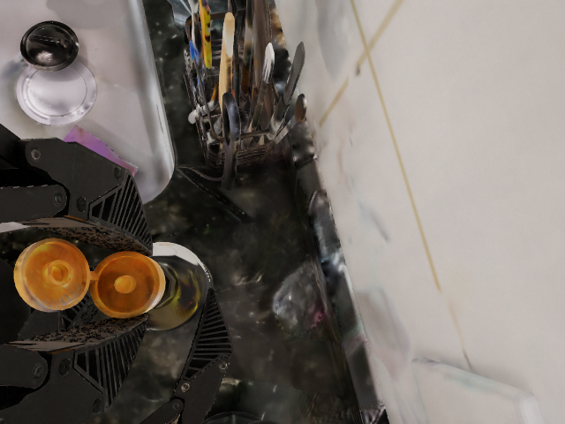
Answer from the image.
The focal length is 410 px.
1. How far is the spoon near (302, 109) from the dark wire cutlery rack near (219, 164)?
177 mm.
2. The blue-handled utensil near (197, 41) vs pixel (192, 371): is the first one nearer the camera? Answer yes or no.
No.
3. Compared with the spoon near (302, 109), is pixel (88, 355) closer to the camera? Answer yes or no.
Yes.
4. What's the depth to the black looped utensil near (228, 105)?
275 mm.
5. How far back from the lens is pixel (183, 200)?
474 mm.
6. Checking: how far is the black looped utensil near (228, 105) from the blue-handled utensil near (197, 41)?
109 mm.
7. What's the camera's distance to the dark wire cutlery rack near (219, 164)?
453 mm.
